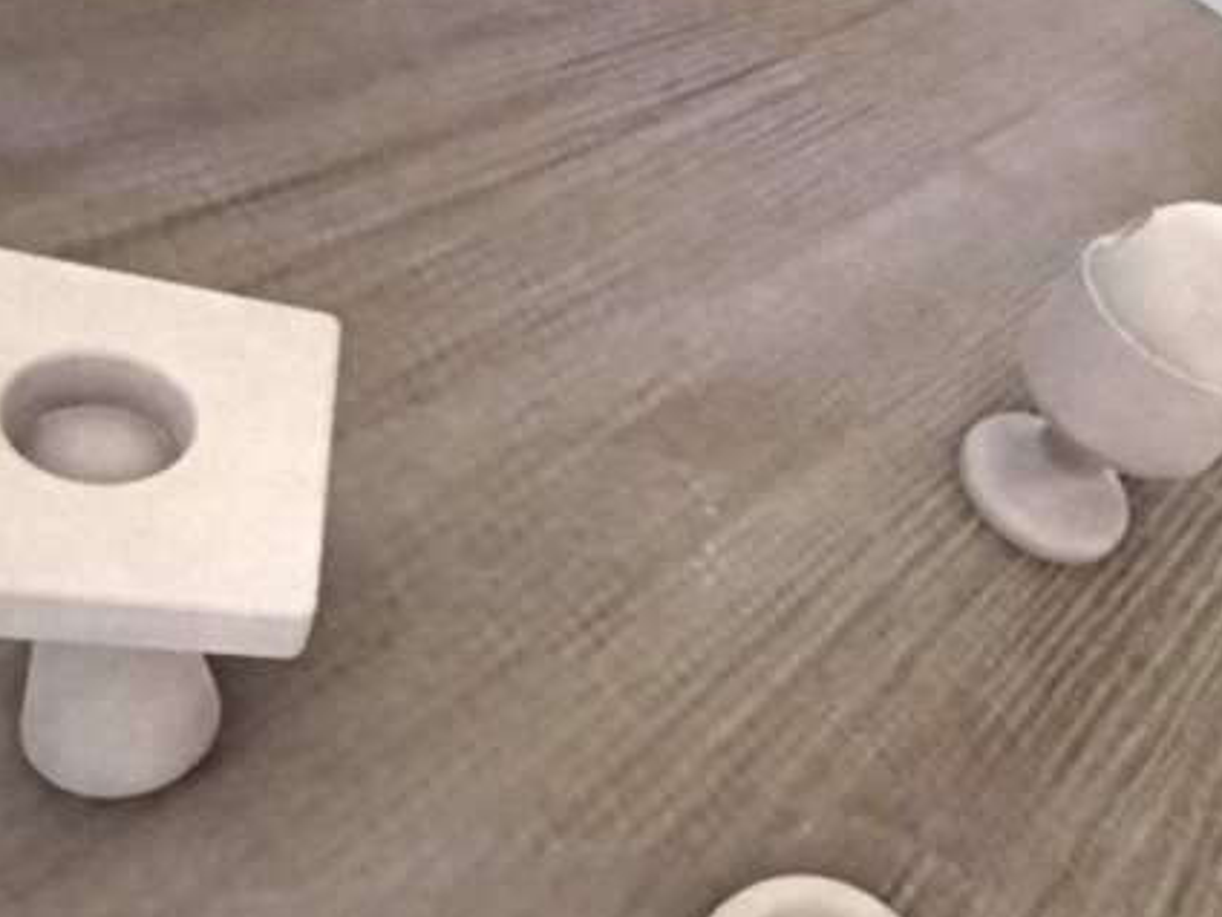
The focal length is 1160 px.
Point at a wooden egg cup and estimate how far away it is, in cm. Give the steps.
Position in the image: (1171, 416)
Edge pixels: (1020, 358), (1184, 477)
Apparent size = √((1184 - 1020)² + (477 - 358)²) = 203 px
True size ≈ 4.1 cm
Depth = focal length × true size / apparent size = 1160 × 4.1 / 203 = 23.4 cm
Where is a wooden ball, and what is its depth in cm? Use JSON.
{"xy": [1217, 258], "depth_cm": 21.1}
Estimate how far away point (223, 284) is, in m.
0.225
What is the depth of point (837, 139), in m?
0.341
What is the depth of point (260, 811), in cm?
16.6
